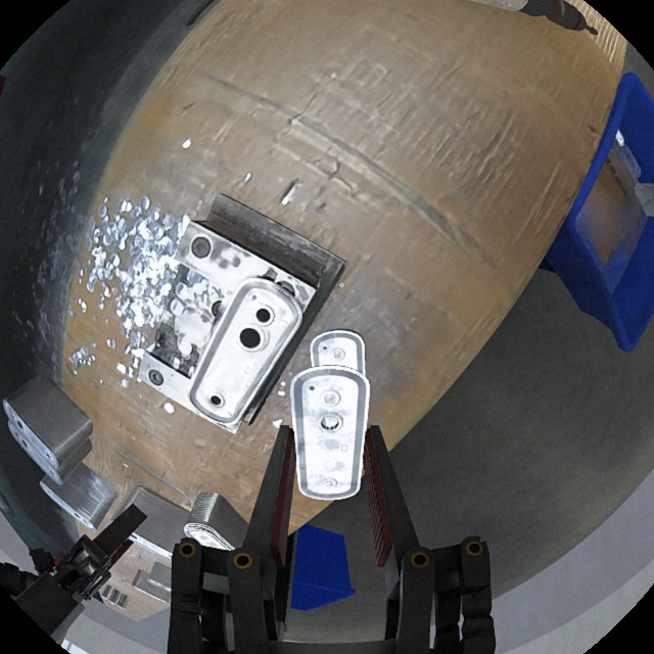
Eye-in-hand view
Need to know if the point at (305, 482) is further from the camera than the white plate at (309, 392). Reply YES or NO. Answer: YES
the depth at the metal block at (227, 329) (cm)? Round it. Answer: Estimated at 15 centimetres.
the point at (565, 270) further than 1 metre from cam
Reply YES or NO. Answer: NO
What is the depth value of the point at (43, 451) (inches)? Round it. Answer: About 7 inches.
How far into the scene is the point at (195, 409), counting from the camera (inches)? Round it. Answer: 6 inches.
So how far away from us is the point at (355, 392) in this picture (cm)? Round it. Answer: Close to 13 centimetres.
